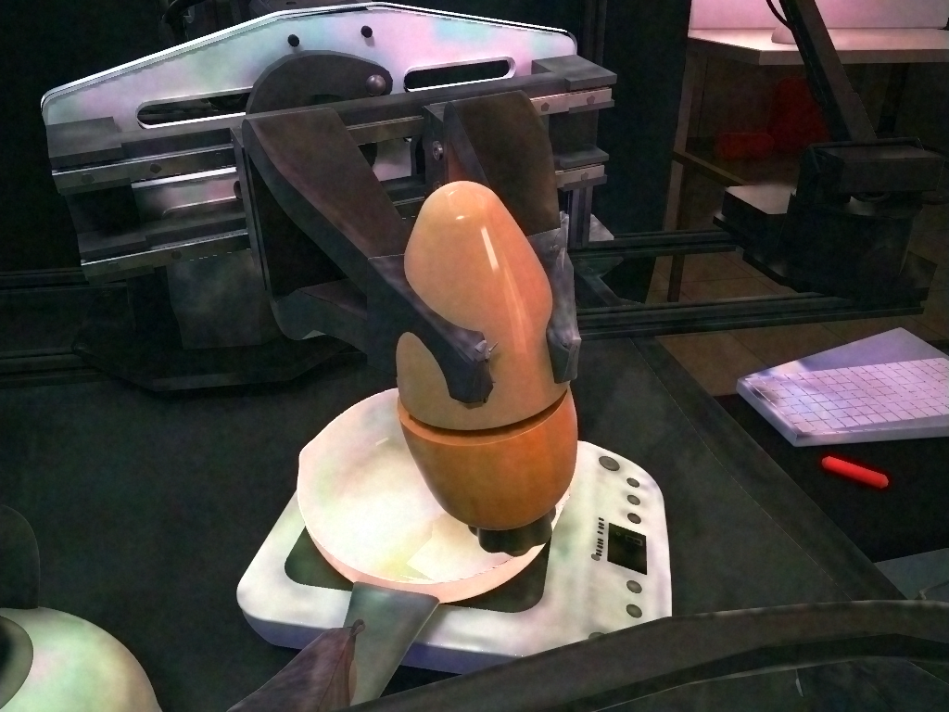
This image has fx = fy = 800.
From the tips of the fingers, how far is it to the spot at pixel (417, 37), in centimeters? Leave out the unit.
16.8

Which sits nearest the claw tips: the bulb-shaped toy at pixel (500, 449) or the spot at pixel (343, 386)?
bulb-shaped toy

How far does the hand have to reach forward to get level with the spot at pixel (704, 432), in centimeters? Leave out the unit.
34.6

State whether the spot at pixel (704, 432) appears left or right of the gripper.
right

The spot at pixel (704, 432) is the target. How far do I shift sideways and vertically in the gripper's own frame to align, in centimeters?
right 13.1, then down 17.3

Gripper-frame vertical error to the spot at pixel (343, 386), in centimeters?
down 16.7

